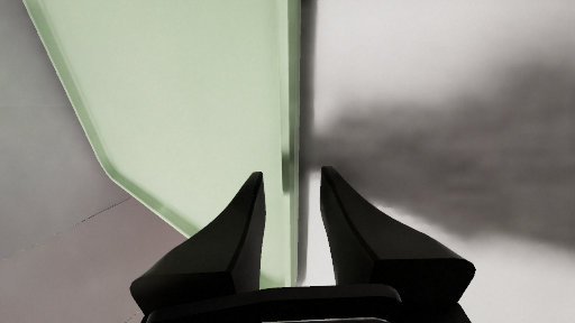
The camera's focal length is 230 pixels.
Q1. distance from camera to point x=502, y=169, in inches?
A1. 3.2 inches

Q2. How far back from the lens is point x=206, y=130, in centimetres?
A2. 17.6 centimetres

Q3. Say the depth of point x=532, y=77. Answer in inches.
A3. 2.7 inches

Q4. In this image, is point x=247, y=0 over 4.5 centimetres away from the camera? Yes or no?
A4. yes

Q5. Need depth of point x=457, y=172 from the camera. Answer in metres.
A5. 0.089 metres

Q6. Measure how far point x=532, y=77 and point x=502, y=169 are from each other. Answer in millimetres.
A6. 30 millimetres

